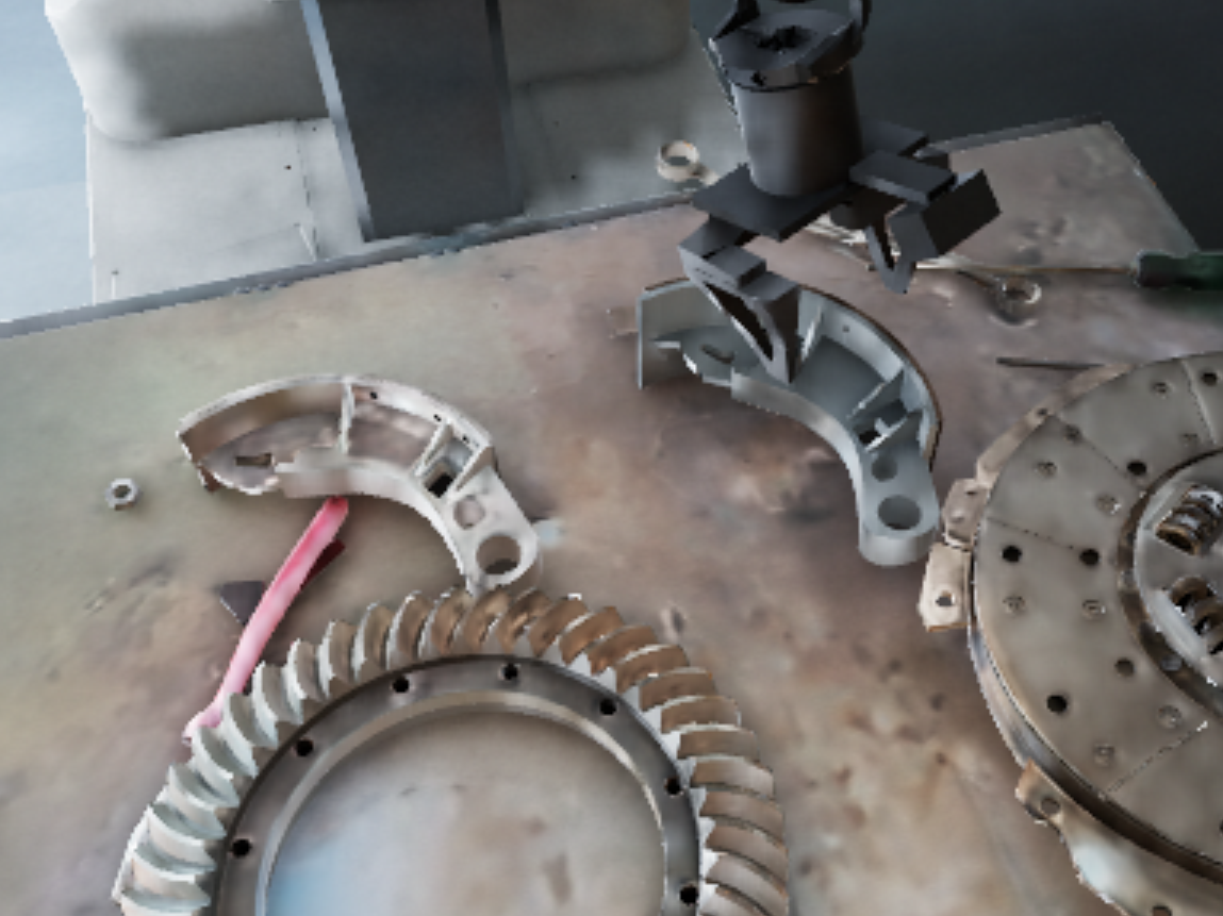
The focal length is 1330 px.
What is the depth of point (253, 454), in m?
0.693
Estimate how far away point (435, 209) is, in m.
0.978
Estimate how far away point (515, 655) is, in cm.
62.6
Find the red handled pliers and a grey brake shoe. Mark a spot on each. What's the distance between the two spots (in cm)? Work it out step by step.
Red handled pliers: pixel (327, 550), depth ≈ 68.5 cm
Grey brake shoe: pixel (403, 429), depth ≈ 69.5 cm
Difference in the image plane ≈ 7.3 cm
Depth difference = 69.5 − 68.5 = 1.0 cm
Total distance = √(difference in the image plane² + depth difference²) = √(7.3² + 1.0²) = 7.4 cm
